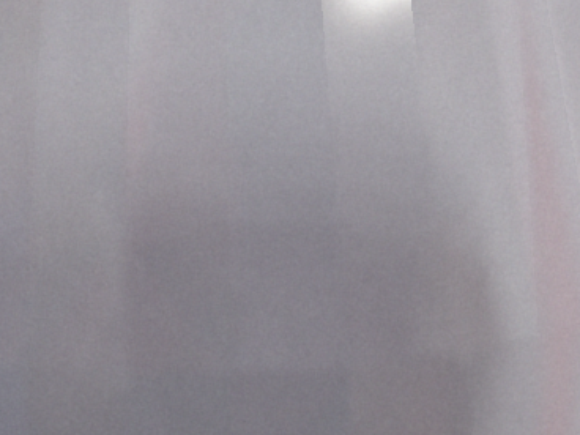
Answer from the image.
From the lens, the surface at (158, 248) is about 0.031 m away.
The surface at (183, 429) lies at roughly 0.031 m from the camera.
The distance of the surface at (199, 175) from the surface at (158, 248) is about 0.003 m.
